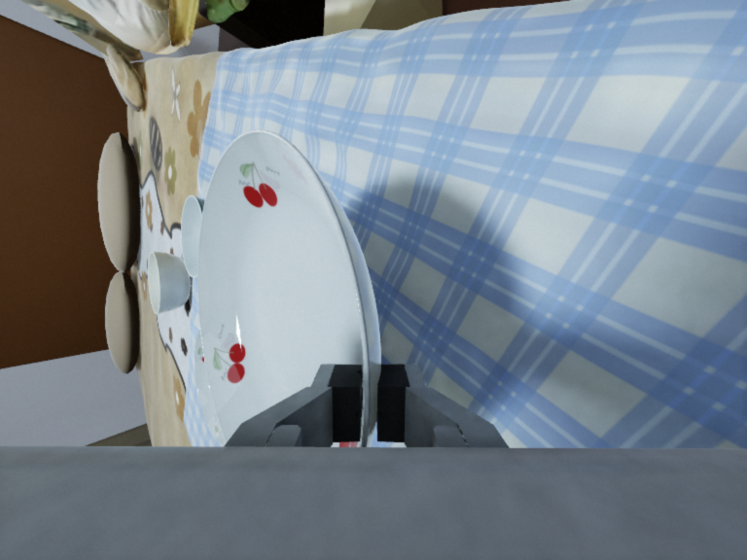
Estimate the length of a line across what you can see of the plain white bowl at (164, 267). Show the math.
Actual size ~ 12.7 cm
Opposite edges: (166, 252), (171, 310)
Size in the image = sqrt((171 - 166)**2 + (310 - 252)**2) = 58 px
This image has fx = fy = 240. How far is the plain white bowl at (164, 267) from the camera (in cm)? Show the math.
Distance from the camera = focal length * actual size / size in the image = 240 * 12.7 / 58 = 52.6 cm
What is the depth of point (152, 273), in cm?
58.5
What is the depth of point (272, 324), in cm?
16.6
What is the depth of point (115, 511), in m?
0.029
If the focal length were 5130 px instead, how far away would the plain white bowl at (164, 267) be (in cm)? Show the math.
Distance from the camera = focal length * actual size / size in the image = 5130 * 12.7 / 58 = 1123.3 cm
